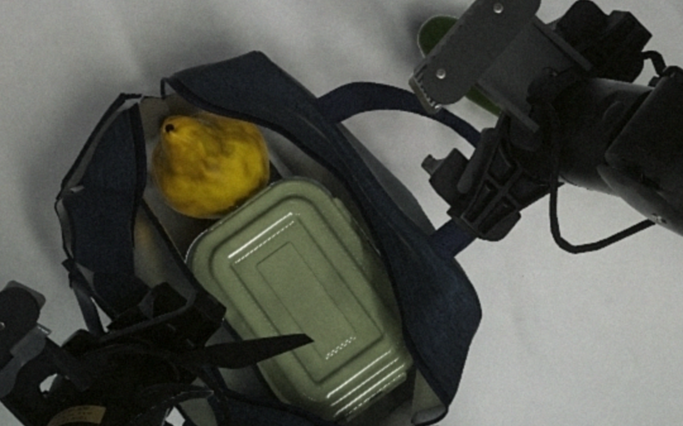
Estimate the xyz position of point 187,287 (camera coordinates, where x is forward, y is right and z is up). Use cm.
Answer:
(140.7, -9.2, -4.5)

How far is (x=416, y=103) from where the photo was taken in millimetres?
1410

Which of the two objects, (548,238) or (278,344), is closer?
(278,344)

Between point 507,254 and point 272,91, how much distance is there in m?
0.238

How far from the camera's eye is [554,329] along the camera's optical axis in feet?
4.939

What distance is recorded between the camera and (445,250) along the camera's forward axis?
1341 millimetres

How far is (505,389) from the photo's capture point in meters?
1.497

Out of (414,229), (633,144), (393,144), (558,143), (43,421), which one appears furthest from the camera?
(393,144)

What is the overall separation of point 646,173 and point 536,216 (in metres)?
0.427

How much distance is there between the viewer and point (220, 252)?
1.433m

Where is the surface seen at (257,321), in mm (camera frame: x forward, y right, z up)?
(1427, -51, -66)

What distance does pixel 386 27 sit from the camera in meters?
1.531

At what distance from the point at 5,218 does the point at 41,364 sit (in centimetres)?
27.3

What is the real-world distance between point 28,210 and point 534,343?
336 millimetres

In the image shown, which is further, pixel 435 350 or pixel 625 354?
pixel 625 354

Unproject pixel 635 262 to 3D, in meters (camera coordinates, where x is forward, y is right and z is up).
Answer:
(1.515, 0.191, -0.032)

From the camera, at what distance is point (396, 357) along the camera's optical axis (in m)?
1.428

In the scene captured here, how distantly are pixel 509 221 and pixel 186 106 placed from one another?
281 mm

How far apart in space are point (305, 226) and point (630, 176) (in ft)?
1.259

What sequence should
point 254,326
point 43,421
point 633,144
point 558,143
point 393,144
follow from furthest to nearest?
1. point 393,144
2. point 254,326
3. point 43,421
4. point 558,143
5. point 633,144

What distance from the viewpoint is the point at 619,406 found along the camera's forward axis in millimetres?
1500

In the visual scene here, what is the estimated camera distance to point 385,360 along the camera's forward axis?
142.5cm

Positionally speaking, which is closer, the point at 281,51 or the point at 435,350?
the point at 435,350
